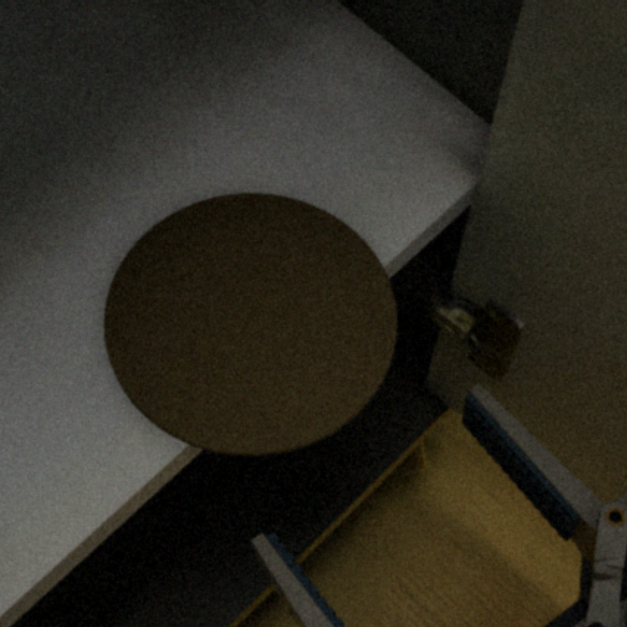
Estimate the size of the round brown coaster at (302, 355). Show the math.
Real span ≈ 9.9 cm
Opposite edges: (104, 324), (397, 324)
Span in pixels = 397 - 104 = 293 px
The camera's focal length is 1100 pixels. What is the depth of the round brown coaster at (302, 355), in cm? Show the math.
Distance from the camera = focal length · real span / span in pixels = 1100 · 9.9 / 293 = 37.2 cm
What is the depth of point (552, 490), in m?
0.34
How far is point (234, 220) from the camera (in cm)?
38.8
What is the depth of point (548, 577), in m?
0.69
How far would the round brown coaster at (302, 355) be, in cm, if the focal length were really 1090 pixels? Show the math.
Distance from the camera = focal length · real span / span in pixels = 1090 · 9.9 / 293 = 36.8 cm
